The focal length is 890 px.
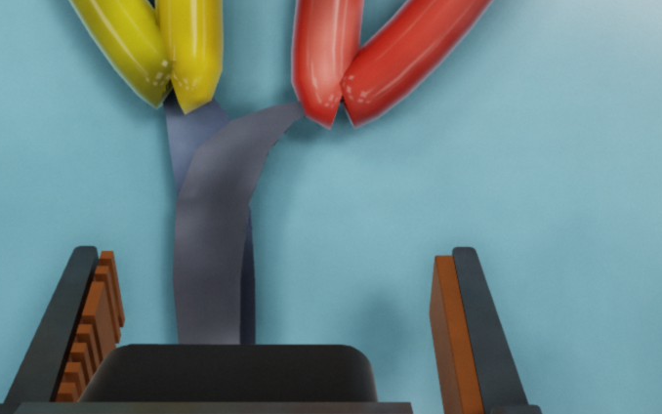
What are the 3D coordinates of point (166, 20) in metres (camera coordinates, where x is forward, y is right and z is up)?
(0.165, -0.031, 0.035)

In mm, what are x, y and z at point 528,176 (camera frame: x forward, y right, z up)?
(178, 39, 6)

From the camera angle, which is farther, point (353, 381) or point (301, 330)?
point (301, 330)

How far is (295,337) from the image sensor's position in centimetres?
17.8

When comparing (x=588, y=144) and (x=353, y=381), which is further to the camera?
(x=588, y=144)

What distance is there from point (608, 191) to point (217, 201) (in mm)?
78

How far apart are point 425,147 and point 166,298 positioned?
0.196ft

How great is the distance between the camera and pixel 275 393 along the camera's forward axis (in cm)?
6.7

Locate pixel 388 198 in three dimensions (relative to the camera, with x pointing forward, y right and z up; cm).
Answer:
(17.8, 1.1, 0.2)

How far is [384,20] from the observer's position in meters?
0.177

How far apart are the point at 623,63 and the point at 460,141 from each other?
0.118 feet

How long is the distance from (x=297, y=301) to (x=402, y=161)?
0.115 feet

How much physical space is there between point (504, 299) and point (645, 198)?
35mm

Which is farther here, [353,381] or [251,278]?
[251,278]

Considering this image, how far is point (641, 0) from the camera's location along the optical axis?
0.178 m

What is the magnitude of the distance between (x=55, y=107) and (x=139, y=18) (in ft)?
0.090

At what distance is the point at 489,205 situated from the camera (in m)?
0.178

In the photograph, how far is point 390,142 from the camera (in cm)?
17.8

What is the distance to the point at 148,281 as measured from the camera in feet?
0.582

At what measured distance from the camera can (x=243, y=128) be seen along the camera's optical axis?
0.170m

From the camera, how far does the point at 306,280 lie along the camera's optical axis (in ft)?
0.583
